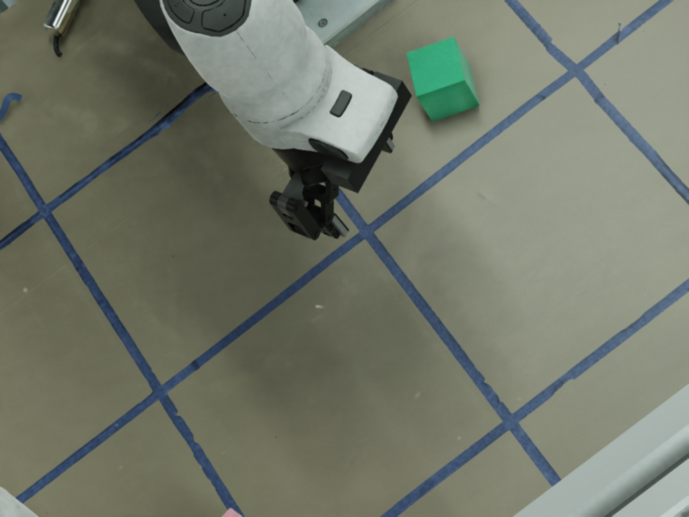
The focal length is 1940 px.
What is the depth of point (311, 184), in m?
1.57
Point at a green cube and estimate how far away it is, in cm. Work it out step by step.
Pixel: (433, 89)
Edge pixels: (430, 44), (454, 114)
Apparent span = √((454 − 430)² + (114 − 44)²) = 74 px
Actual span ≈ 6.9 cm
Depth = focal length × actual span / apparent span = 1940 × 6.9 / 74 = 180.9 cm
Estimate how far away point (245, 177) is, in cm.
184.5
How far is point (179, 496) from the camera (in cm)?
173.0
